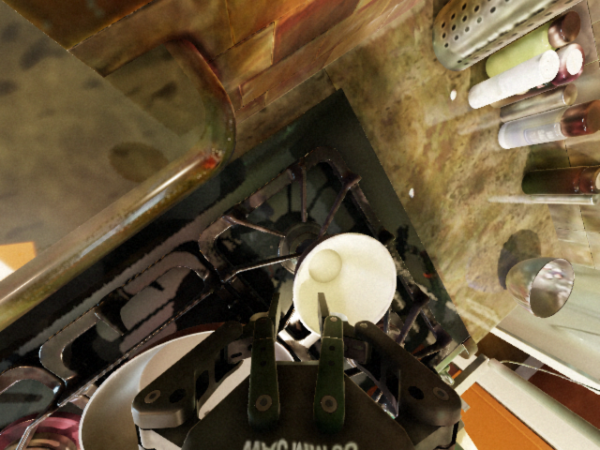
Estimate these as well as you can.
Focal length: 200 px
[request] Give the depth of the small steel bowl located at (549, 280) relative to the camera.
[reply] ~424 mm
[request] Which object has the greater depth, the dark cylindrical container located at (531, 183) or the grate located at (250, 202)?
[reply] the dark cylindrical container
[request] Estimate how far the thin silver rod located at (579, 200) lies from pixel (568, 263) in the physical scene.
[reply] ~127 mm
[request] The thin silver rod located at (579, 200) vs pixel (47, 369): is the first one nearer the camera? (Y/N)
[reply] N
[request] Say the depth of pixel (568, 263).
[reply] ~389 mm
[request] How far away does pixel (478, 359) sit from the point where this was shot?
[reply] ~630 mm
